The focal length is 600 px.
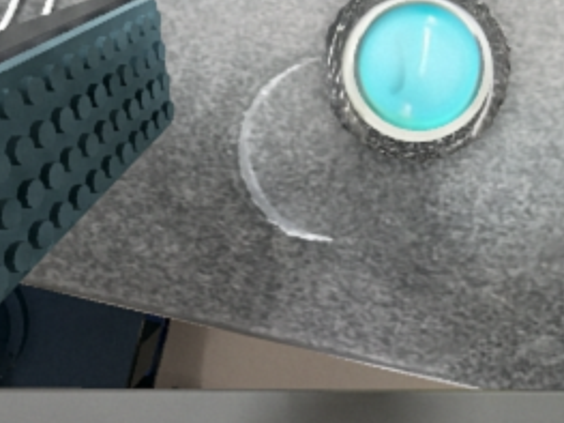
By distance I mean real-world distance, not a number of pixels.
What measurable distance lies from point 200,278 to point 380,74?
142mm

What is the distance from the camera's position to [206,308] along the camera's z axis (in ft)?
1.061

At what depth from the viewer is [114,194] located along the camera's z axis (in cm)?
32.0

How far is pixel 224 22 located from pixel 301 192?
0.090 meters

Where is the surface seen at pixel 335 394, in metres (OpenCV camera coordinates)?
(0.002, 0.006, 0.024)

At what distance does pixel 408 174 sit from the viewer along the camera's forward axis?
29.0 cm

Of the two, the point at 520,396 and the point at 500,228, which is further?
the point at 500,228

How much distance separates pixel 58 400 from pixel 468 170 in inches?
10.93

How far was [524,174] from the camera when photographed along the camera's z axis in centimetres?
27.9

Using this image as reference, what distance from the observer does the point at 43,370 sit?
96.1cm

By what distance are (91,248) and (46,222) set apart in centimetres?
26.0

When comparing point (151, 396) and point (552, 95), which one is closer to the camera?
point (151, 396)

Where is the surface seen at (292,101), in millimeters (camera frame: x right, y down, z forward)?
(6, -54, 293)

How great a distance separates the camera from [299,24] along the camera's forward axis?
285mm

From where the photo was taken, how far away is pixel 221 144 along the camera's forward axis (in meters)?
0.305

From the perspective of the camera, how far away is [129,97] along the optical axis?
95 millimetres
